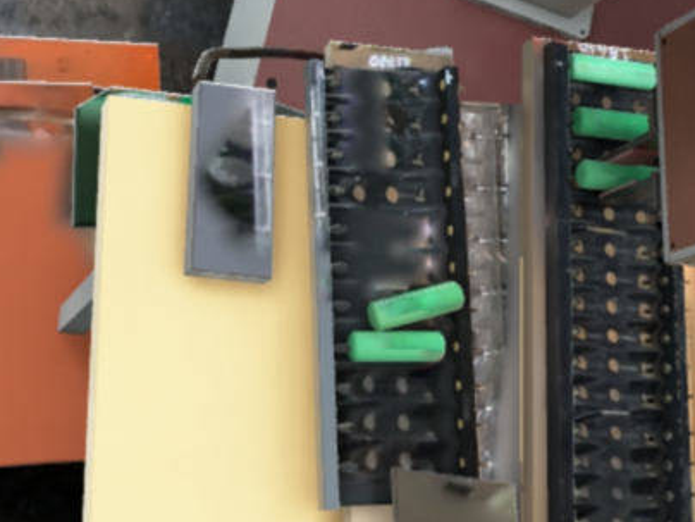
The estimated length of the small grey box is 132 millimetres.
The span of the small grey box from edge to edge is 57 millimetres.
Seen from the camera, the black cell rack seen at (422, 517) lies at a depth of 767 millimetres.
